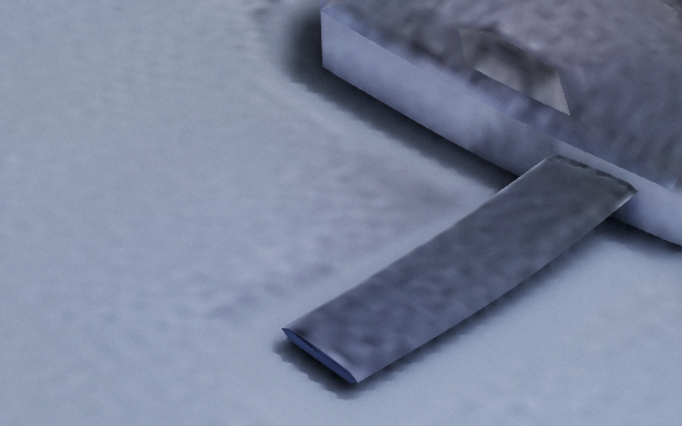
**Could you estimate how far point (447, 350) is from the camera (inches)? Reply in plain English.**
Looking through the camera, point (447, 350) is about 6.7 inches away.

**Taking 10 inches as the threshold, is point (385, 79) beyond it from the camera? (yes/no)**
No.

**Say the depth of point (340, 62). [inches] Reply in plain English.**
The distance between the lens and point (340, 62) is 8.4 inches.

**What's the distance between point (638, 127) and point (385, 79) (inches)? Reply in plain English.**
As the crow flies, point (638, 127) to point (385, 79) is 1.4 inches.

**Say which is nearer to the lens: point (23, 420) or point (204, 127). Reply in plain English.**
In the depth comparison of point (23, 420) and point (204, 127), the closer one is point (23, 420).

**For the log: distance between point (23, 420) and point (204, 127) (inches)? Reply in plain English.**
From point (23, 420) to point (204, 127) it is 2.1 inches.

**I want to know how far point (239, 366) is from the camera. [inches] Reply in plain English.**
The z-distance from the camera to point (239, 366) is 6.7 inches.

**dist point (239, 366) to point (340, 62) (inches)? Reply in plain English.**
Taking depth into account, point (239, 366) and point (340, 62) are 2.1 inches apart.

